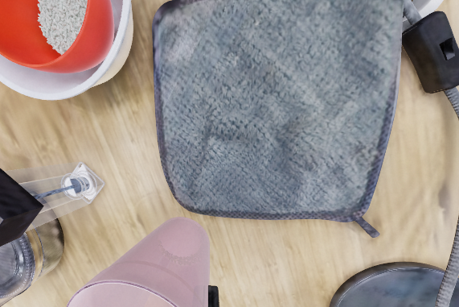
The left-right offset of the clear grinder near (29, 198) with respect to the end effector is 144 millimetres left.
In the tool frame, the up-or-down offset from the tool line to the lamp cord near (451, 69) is 155 millimetres up.
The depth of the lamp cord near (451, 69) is 116 millimetres.
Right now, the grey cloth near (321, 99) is 181 millimetres from the gripper tips.
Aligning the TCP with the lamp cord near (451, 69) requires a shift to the right.
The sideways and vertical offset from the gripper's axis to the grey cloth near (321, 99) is 101 millimetres right and 137 millimetres up.
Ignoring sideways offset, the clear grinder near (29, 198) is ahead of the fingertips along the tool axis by 34 millimetres.
